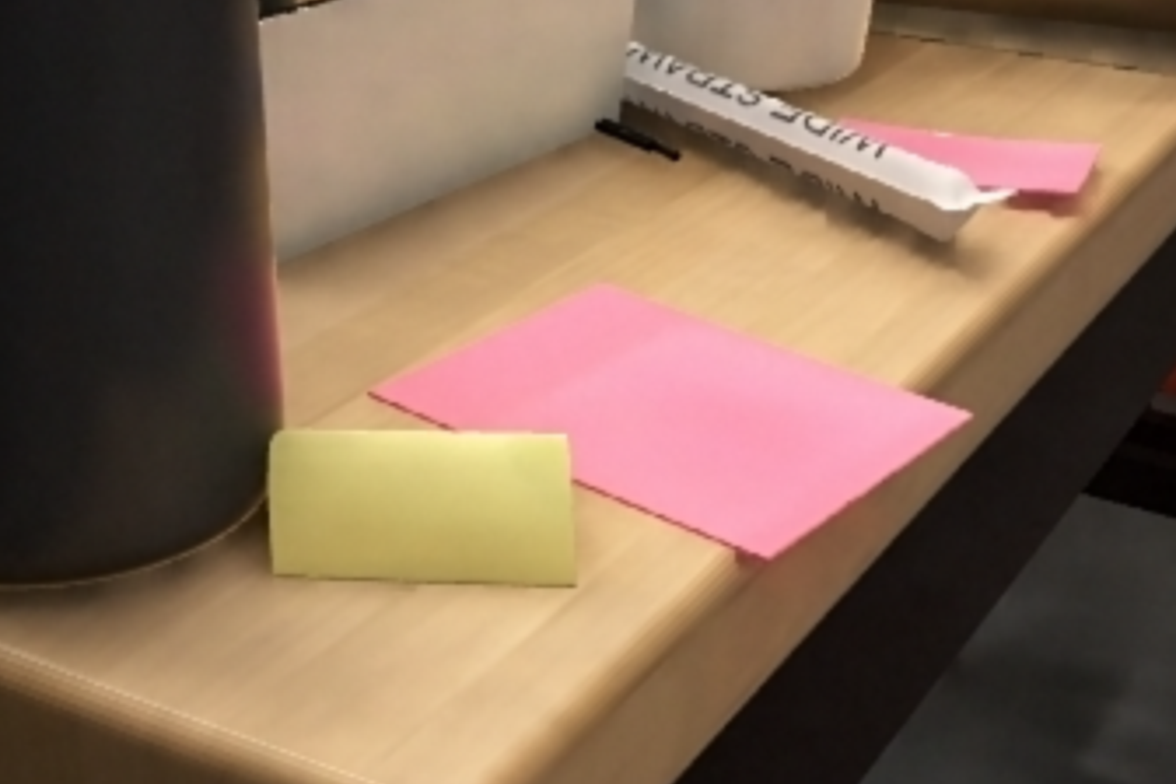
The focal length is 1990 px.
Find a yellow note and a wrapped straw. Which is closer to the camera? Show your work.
Yellow note: at (425, 512), depth: about 35.4 cm
Wrapped straw: at (775, 141), depth: about 53.5 cm
Compare the depths: 35.4 < 53.5
Closer: yellow note
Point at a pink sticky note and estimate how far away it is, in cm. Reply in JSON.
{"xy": [645, 379], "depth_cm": 42.7}
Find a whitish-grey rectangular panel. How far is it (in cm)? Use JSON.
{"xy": [365, 110], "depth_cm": 47.9}
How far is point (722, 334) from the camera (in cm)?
45.0
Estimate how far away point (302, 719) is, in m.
0.314
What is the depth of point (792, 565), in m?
0.392
